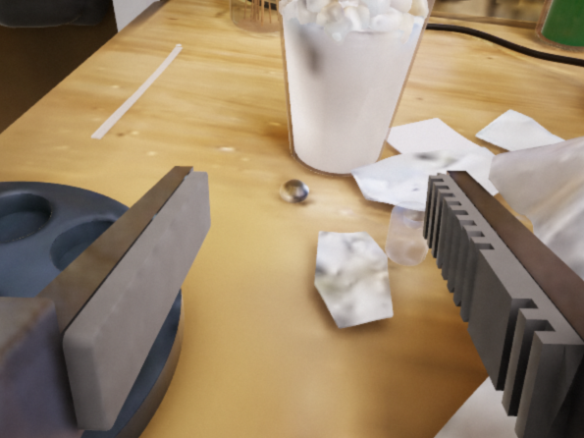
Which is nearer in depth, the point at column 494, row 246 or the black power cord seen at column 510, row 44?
the point at column 494, row 246
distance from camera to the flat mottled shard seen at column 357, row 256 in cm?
25.8 centimetres
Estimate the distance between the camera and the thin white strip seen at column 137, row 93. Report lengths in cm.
39.8 centimetres
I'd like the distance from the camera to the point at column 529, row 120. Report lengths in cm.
37.8 centimetres
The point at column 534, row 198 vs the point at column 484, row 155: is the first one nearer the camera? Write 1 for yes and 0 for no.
1
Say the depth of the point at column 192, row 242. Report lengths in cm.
8.7 centimetres
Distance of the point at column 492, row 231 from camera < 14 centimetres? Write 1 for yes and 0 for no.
1
